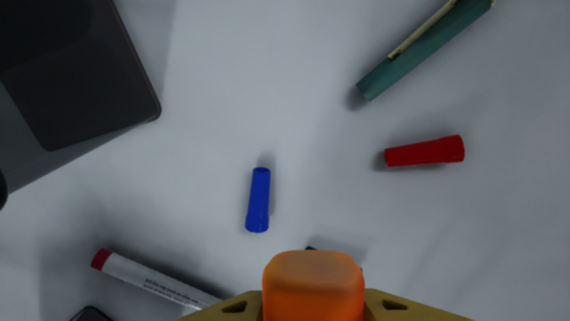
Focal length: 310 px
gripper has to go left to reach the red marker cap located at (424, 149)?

No.

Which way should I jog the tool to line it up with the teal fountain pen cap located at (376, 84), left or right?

right

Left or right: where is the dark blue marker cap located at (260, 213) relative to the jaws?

left

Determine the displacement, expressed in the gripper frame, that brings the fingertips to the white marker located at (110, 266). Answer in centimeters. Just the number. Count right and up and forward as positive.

[-12, -6, 9]

